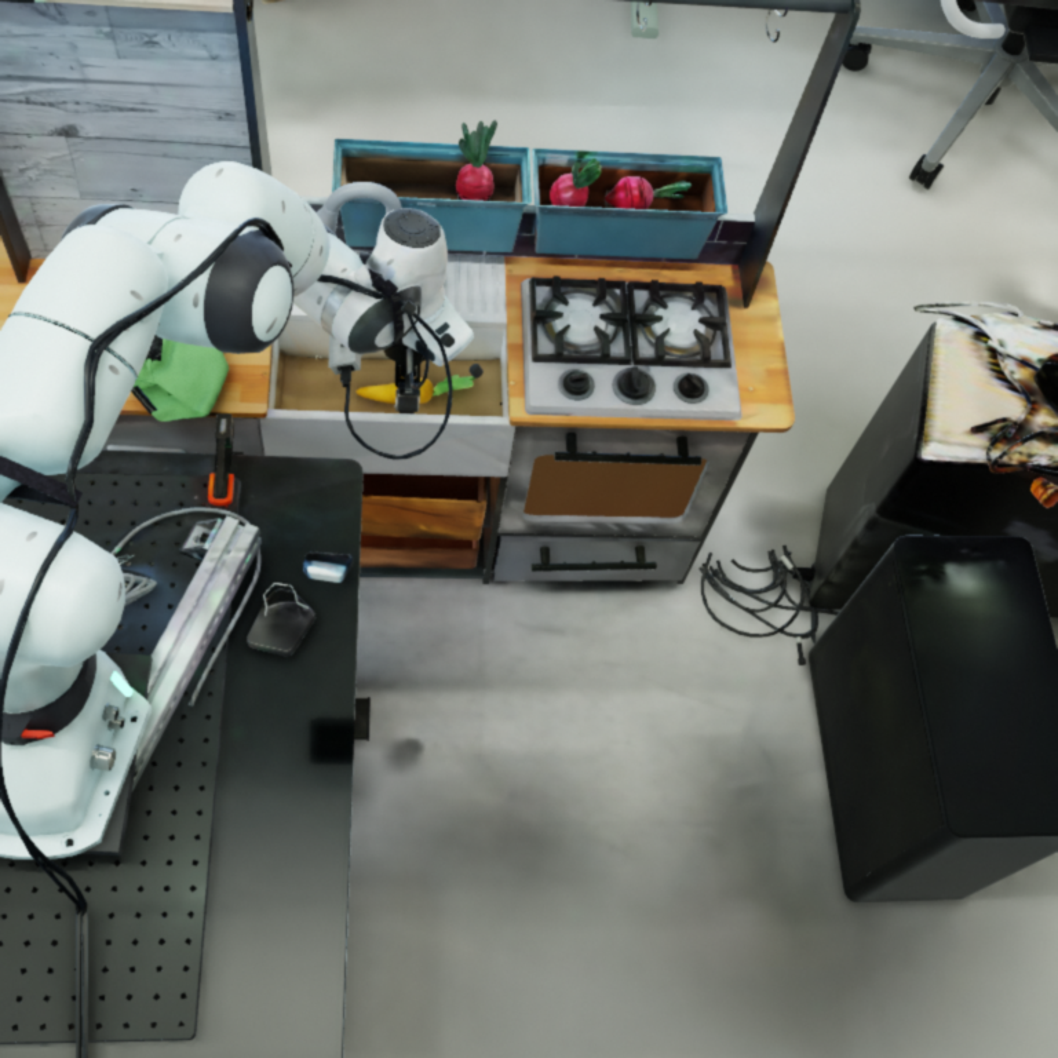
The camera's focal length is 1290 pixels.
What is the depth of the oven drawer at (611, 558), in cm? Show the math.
True span ≈ 33.1 cm
Edge pixels: (495, 558), (691, 558)
Span in pixels = 691 − 495 = 196 px
Depth = focal length × true span / span in pixels = 1290 × 33.1 / 196 = 217.9 cm
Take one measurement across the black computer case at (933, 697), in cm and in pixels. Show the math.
True span ≈ 57.6 cm
Edge pixels: (933, 536), (933, 900)
Span in pixels = 900 − 536 = 364 px
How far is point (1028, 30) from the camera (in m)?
2.57
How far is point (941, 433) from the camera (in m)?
1.84
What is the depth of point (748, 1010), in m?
1.97
